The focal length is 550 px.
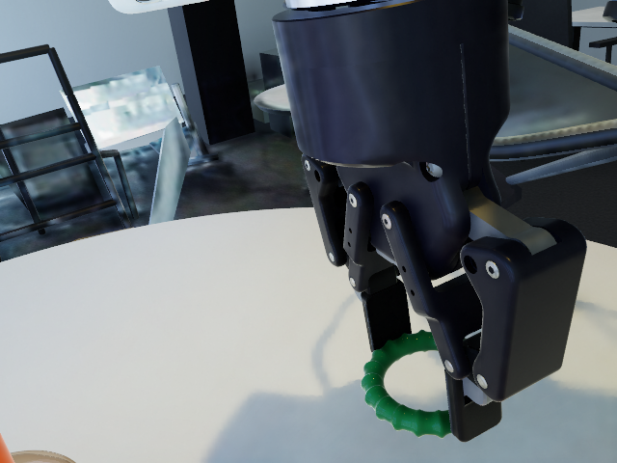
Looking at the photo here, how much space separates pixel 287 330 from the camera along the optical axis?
0.413 metres

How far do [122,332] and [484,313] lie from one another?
344 millimetres

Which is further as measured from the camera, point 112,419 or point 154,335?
point 154,335

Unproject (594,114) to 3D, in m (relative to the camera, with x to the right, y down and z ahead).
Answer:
(0.377, -0.155, 0.723)

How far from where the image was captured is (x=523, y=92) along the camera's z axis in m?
0.828

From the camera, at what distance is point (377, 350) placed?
0.266 m

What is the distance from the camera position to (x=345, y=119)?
0.165 metres

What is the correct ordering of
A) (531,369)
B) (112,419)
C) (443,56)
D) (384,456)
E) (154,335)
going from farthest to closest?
(154,335) > (112,419) > (384,456) > (531,369) > (443,56)

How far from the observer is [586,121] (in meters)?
0.724

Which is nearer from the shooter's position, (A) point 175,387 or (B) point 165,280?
(A) point 175,387

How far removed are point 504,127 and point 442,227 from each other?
0.695 m

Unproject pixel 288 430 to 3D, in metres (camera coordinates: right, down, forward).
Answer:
(-0.012, 0.117, 0.322)

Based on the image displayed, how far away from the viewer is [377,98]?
15.7 cm

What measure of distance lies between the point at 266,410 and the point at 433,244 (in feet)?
0.659

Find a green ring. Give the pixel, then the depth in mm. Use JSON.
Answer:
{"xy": [419, 421], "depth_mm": 225}

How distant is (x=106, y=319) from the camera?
1.501 feet

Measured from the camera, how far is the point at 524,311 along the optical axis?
15.4 centimetres

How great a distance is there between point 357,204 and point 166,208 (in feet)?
4.664
